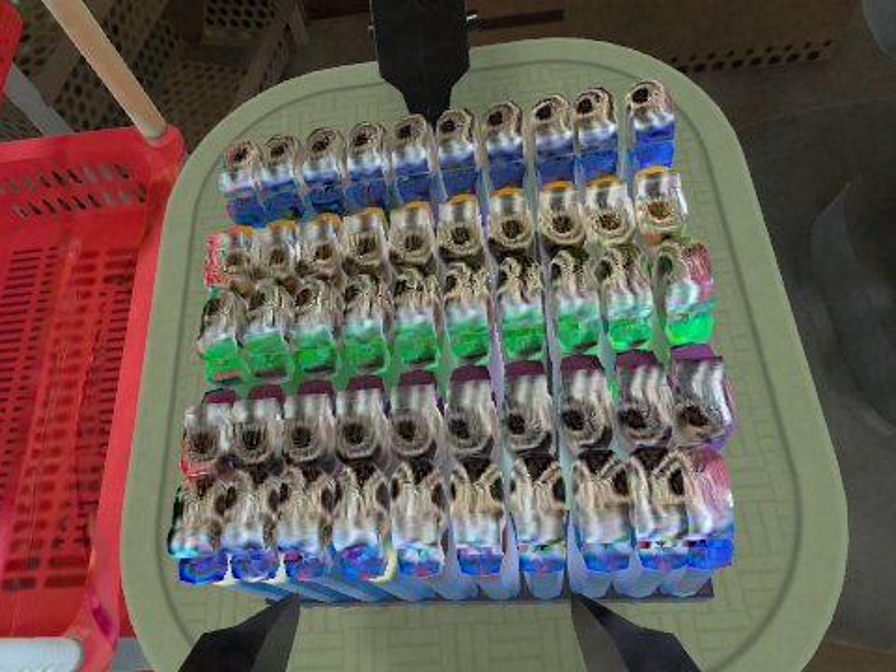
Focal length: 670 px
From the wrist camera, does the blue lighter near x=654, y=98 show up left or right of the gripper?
right
